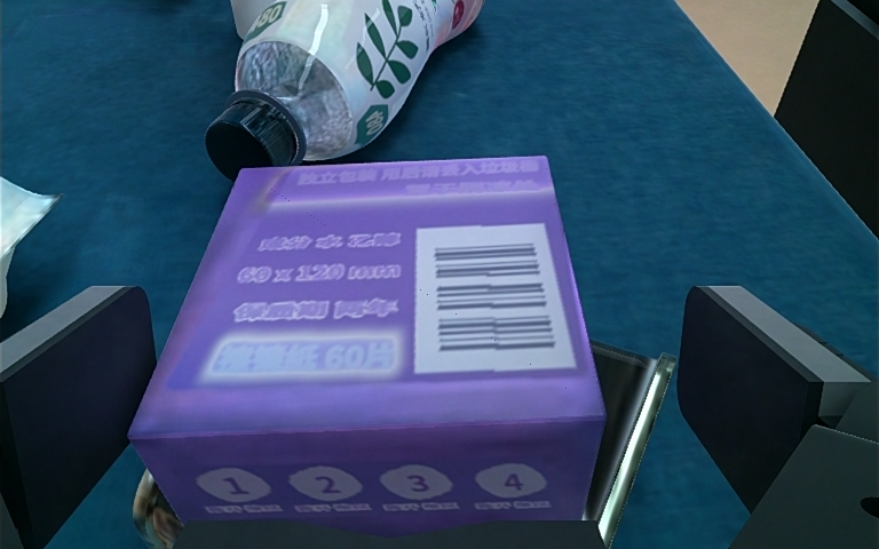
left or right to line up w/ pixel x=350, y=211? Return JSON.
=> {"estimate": "left"}
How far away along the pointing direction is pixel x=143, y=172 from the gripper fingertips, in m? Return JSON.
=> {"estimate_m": 0.192}
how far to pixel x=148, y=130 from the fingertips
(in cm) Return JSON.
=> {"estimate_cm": 25.7}
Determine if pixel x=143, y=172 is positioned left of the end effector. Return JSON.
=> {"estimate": true}
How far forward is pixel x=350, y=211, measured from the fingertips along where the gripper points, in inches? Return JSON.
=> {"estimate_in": 1.0}
